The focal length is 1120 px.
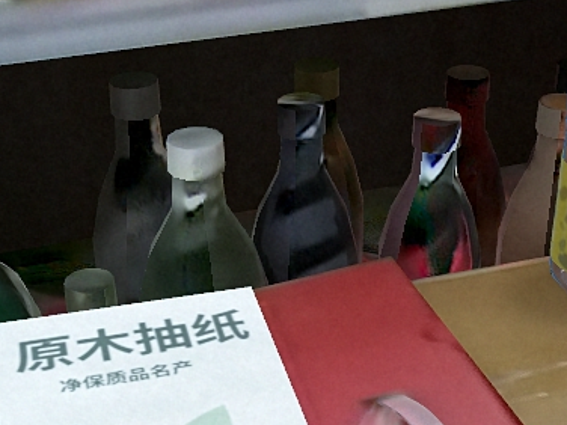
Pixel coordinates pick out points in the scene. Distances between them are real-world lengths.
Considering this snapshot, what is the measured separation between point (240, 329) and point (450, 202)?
0.731ft

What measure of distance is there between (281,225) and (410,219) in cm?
9.6

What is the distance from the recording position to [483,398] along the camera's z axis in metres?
0.557

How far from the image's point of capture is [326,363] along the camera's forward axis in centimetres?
59.5

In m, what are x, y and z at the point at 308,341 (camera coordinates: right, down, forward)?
(0.014, 0.071, 0.613)

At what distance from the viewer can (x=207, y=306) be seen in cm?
61.2

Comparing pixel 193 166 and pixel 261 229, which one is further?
pixel 261 229

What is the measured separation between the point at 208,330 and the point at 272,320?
5.3 cm

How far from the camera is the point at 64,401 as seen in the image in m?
0.537

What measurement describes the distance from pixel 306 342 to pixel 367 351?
35mm

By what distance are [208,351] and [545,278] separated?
25.0 cm

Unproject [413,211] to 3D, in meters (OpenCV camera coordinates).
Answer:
(0.089, 0.000, 0.761)

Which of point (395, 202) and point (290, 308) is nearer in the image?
point (290, 308)

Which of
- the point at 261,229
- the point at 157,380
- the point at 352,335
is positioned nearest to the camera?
the point at 157,380

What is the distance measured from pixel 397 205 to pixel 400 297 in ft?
0.482

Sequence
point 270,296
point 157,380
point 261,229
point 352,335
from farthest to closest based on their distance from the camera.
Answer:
point 261,229
point 270,296
point 352,335
point 157,380

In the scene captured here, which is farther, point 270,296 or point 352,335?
point 270,296

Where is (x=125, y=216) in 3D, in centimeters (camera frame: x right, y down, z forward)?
(-10.5, 0.3, 74.6)

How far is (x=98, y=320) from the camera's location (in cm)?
59.7

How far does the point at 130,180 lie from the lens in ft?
2.438

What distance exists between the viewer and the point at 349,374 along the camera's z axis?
585mm

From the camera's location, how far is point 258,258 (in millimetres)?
718

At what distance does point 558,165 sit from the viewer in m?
0.760
